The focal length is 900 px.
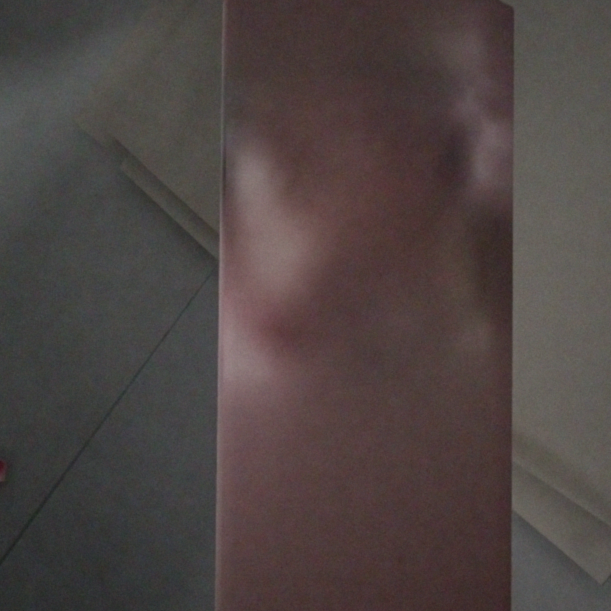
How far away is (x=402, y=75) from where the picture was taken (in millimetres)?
105

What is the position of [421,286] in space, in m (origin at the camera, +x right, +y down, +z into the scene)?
(0.013, -0.002, 0.101)

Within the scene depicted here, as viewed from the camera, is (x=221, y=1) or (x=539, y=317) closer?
(x=539, y=317)

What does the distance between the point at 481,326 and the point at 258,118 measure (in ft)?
0.115

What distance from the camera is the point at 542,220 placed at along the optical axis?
0.250m

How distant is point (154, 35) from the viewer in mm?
410

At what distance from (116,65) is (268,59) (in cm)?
33.3

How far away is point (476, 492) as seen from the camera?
3.83 inches

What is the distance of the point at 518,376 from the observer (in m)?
0.235

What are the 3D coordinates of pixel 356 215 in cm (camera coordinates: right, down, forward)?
(0.6, -1.0, 10.3)

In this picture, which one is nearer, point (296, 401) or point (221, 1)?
point (296, 401)

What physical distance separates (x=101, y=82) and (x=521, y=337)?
10.28 inches

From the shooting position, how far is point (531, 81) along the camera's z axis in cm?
27.1

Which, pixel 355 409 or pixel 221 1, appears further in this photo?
pixel 221 1

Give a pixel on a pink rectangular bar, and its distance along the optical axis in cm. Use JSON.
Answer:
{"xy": [349, 75], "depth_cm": 10.5}

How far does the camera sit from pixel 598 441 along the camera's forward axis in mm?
216

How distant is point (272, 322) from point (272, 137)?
0.022 metres

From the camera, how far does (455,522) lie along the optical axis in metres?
0.097
